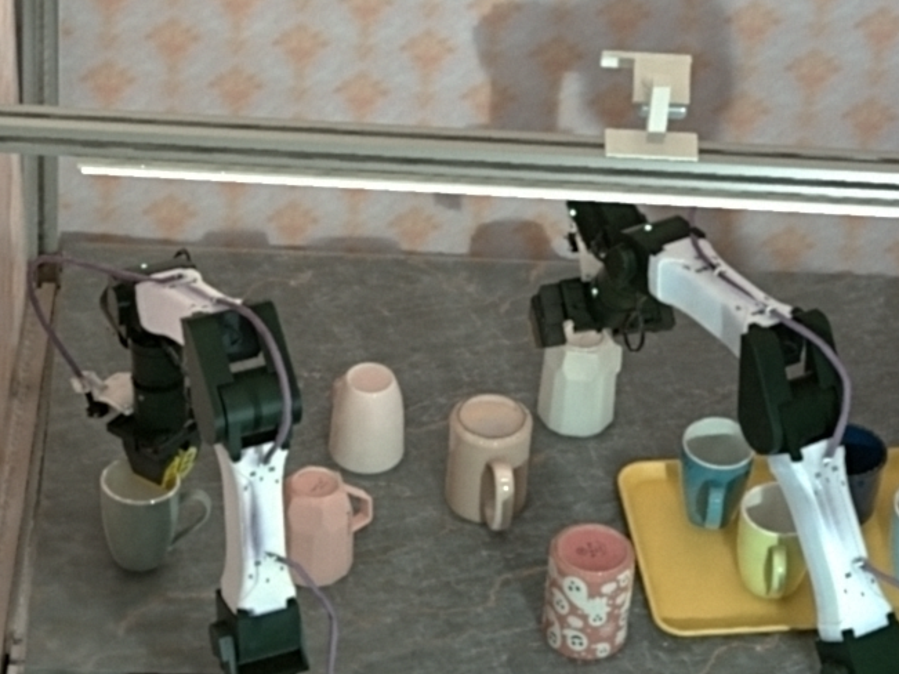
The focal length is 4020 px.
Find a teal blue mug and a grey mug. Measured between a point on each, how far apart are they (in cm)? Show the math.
Teal blue mug: at (722, 486), depth ≈ 422.9 cm
Grey mug: at (133, 542), depth ≈ 419.4 cm
Offset in the image plane ≈ 62.2 cm
Depth offset = 422.9 - 419.4 = 3.5 cm
Straight-line distance = sqrt(offset in the image plane^2 + depth offset^2) = sqrt(62.2^2 + 3.5^2) = 62.3 cm
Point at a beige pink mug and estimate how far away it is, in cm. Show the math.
Pixel: (490, 431)
Edges: (484, 521), (493, 393)
Apparent span = sqrt((493 - 484)^2 + (521 - 393)^2) = 128 px
Physical span ≈ 13.8 cm
Depth = focal length * physical span / apparent span = 4020 * 13.8 / 128 = 433.4 cm
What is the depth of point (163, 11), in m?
4.48
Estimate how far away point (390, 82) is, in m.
4.52
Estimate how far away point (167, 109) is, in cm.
456.4
